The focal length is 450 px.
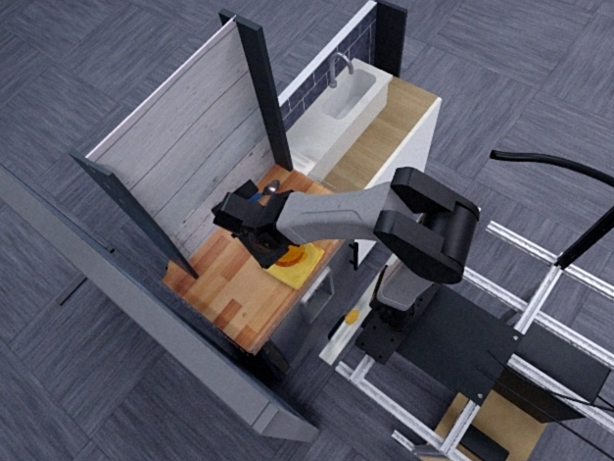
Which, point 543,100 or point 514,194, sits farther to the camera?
point 543,100

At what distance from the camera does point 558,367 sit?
107.5 cm

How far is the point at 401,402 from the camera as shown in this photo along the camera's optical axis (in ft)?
4.570

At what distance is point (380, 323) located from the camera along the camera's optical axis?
882 mm

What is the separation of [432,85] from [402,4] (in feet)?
1.682

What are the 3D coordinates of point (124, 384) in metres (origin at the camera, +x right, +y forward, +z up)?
(-0.617, 1.492, -0.519)

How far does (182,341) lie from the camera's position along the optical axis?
2.251ft

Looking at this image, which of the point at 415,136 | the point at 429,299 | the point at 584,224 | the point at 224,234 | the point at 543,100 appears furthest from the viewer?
the point at 543,100

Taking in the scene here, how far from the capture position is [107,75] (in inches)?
84.39

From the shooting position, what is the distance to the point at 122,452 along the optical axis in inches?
55.07

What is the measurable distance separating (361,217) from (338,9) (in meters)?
1.943

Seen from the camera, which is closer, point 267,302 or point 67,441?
point 267,302

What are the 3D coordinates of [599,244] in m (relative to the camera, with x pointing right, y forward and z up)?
(0.977, 1.553, -0.048)

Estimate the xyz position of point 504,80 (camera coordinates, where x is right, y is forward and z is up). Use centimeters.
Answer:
(80.7, 189.0, 61.1)

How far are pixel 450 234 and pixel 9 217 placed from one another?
193.2 cm

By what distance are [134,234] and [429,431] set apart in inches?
52.29

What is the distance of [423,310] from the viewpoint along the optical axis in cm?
88.6

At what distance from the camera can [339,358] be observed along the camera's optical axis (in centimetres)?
146.7

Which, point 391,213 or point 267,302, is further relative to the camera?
point 267,302

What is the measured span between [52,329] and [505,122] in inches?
74.32

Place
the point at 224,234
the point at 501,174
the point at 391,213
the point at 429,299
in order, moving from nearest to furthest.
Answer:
1. the point at 391,213
2. the point at 429,299
3. the point at 224,234
4. the point at 501,174

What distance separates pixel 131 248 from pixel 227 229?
3.679 ft

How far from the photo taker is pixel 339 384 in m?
1.432
